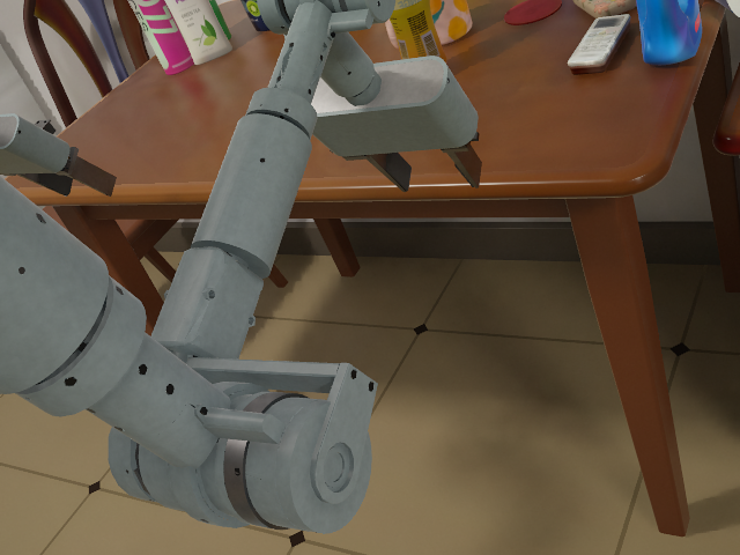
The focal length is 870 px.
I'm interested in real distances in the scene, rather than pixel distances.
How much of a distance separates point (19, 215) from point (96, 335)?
0.061m

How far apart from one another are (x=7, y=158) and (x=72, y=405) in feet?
2.766

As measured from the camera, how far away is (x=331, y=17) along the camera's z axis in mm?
616

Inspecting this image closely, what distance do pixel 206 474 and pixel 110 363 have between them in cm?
9.6

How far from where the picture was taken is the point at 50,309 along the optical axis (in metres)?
0.346

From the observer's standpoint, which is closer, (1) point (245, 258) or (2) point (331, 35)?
(1) point (245, 258)

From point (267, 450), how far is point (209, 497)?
53mm

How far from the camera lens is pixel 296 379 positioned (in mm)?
465

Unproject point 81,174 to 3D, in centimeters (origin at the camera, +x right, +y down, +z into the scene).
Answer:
(-39.5, -14.2, 118.7)

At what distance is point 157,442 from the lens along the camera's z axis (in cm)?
42.1

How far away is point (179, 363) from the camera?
1.395ft

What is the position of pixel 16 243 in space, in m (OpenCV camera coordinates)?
(-0.136, -0.013, 0.335)

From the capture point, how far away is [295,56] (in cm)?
59.8

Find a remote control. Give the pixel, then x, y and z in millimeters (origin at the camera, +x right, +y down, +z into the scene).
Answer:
(586, 56), at (284, -290, 1136)

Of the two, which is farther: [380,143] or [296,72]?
[380,143]

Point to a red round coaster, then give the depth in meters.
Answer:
[527, 12], 1.362 meters

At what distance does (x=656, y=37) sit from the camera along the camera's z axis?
105.7 cm

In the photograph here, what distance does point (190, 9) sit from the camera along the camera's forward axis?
166.8cm

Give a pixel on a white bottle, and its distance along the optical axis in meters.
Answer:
[206,49], 1.710 meters

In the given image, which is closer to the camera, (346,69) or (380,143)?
(346,69)
